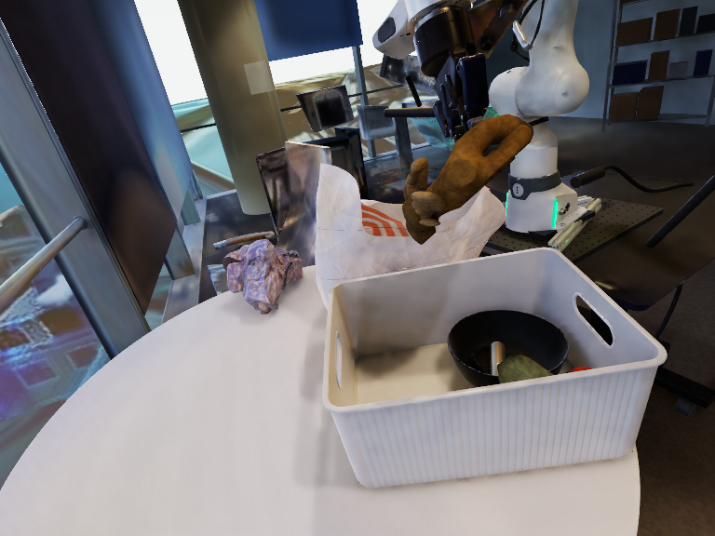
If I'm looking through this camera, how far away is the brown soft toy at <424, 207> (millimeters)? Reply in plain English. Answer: Seen from the camera, the brown soft toy at <424, 207> lies at a depth of 507 mm.
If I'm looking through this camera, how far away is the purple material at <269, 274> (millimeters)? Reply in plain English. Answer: Seen from the camera, the purple material at <269, 274> lies at a depth of 991 mm.
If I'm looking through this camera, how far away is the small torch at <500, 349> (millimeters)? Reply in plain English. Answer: Seen from the camera, the small torch at <500, 349> lies at a depth of 679 mm.
